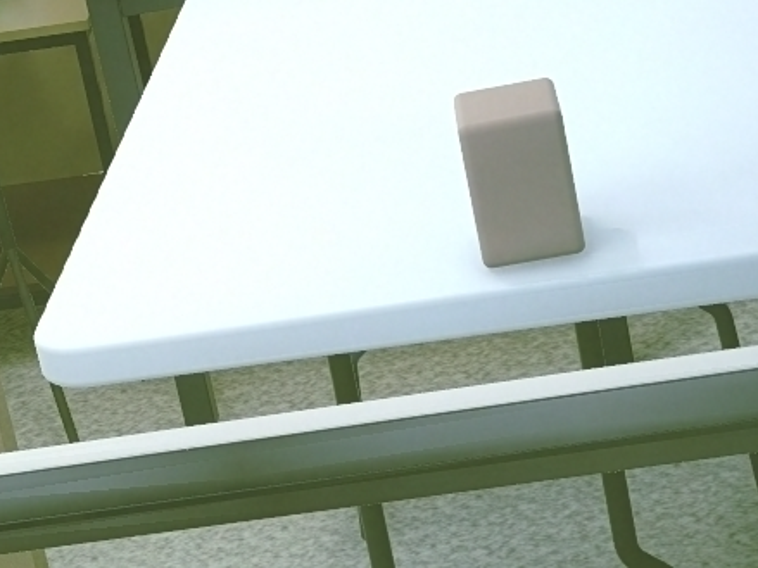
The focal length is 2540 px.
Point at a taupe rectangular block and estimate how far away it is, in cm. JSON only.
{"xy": [506, 138], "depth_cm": 217.1}
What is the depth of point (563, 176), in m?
2.18
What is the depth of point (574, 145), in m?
2.45
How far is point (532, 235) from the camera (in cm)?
219.6
